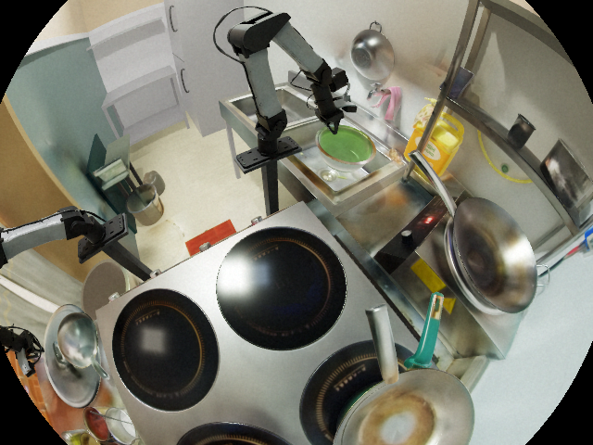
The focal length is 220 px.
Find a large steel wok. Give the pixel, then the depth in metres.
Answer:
[499,274], 0.470 metres

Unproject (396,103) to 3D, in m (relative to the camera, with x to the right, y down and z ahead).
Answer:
(0.472, -0.564, 0.863)

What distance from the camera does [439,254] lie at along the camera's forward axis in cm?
47.8

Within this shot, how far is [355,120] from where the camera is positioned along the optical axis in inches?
45.62

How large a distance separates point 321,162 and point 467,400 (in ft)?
3.972

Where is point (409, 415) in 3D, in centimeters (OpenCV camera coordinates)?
(20.7, 35.5, 25.5)

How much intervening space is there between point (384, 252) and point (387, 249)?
0.048ft

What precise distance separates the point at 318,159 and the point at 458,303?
3.349 feet

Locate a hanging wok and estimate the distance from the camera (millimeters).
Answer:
(372, 65), 810 millimeters

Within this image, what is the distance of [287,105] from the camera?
4.779 ft

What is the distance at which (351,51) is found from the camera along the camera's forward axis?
83.6 cm

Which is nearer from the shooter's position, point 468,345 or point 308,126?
point 468,345

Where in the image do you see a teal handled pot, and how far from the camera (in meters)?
(430, 333), 0.305 meters

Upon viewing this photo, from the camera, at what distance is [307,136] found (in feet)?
3.926

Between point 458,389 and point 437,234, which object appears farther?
point 437,234

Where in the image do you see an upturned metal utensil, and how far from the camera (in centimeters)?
[83,344], 37.8 centimeters

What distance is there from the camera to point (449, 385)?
0.785 feet

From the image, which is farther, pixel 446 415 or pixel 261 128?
pixel 261 128

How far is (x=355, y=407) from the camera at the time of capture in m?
0.248

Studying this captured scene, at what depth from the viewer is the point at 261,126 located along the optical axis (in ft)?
2.048

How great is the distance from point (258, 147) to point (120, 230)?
0.482 m
